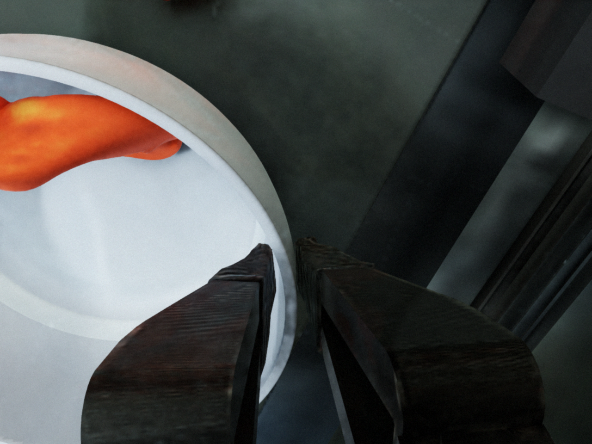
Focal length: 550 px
What distance separates pixel column 363, row 253 from the camera?
Answer: 20.0 centimeters
Report the point-to-point distance between pixel column 240, row 290 and pixel column 363, row 253.
Answer: 9.6 centimeters
Of pixel column 299, row 365 and pixel column 3, row 198, which has the smaller depth?
Answer: pixel column 3, row 198
State how much farther from the camera pixel column 451, row 86 is than pixel column 512, row 358.
Answer: 9.2 centimeters
